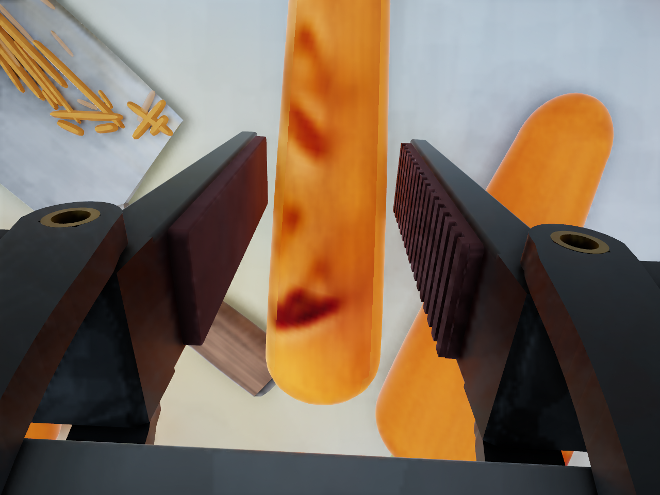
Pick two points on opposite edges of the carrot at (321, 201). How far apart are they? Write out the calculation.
True size ≈ 3.1 cm
Edge pixels: (274, 199), (386, 204)
Size in the image = √((386 - 274)² + (204 - 199)²) = 112 px
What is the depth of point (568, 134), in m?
0.136
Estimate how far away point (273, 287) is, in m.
0.120
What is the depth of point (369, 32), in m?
0.099
